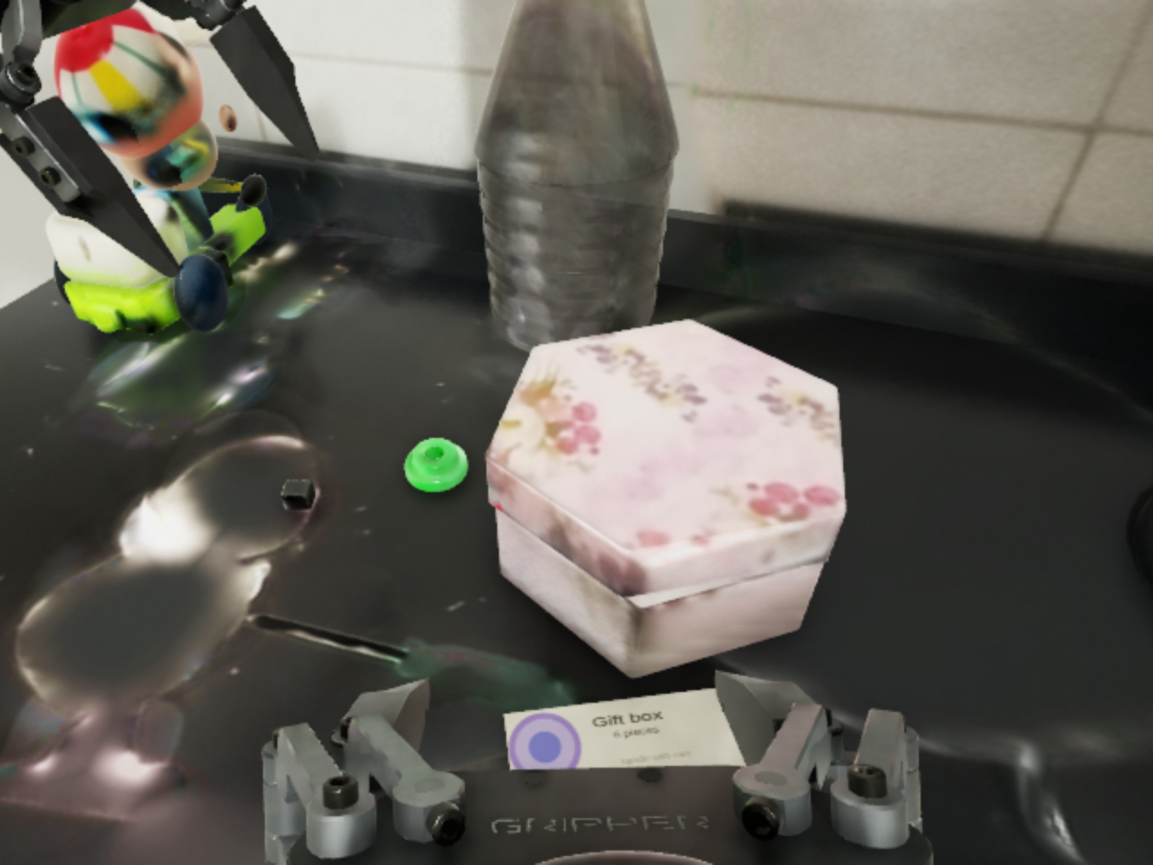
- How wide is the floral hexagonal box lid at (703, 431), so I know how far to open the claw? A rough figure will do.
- About 6 in, judging by the image.
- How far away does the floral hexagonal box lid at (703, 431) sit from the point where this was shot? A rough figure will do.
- The floral hexagonal box lid at (703, 431) sits about 12 in away.
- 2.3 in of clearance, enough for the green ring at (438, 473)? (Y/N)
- Y.
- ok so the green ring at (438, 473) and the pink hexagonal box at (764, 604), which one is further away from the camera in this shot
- Looks like the green ring.
